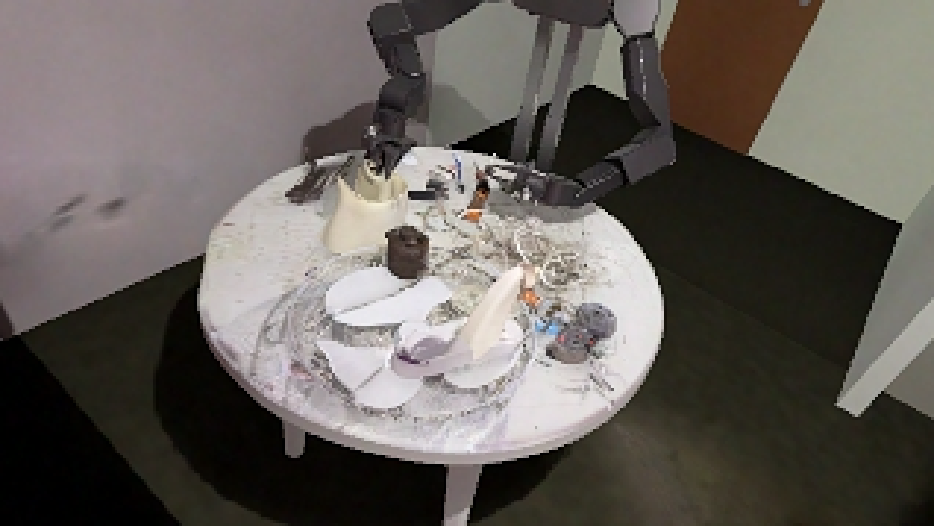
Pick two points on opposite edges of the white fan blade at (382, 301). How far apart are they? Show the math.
Actual span ≈ 22.6 cm
Opposite edges: (326, 292), (431, 310)
Apparent span = √((431 - 326)² + (310 - 292)²) = 107 px
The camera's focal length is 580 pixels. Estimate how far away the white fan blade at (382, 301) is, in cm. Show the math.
Depth = focal length · actual span / apparent span = 580 · 22.6 / 107 = 122.5 cm
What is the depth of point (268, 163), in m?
2.433
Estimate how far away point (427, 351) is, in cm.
105.6
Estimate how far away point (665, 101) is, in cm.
152.6
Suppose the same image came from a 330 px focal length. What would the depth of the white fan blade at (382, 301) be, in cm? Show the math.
Depth = focal length · actual span / apparent span = 330 · 22.6 / 107 = 69.7 cm
